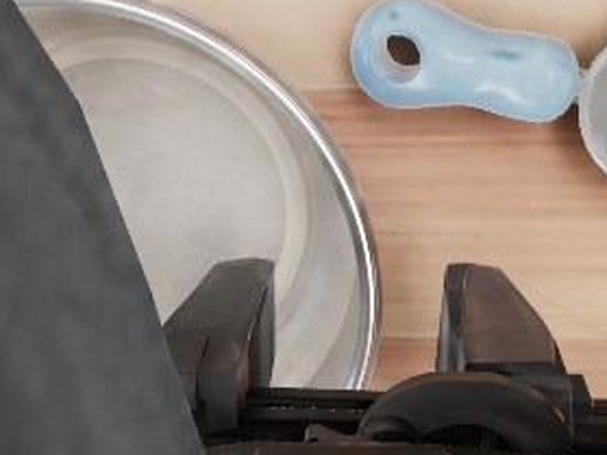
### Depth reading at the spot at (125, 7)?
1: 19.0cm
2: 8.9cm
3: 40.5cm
1: 19.0cm

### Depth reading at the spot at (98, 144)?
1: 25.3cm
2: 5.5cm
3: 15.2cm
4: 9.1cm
1: 25.3cm

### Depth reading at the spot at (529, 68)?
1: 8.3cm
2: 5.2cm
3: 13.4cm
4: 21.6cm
4: 21.6cm

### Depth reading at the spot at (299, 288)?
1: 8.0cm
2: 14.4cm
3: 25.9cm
3: 25.9cm

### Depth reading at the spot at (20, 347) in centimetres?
2.1cm

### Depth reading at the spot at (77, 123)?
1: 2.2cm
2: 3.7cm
1: 2.2cm

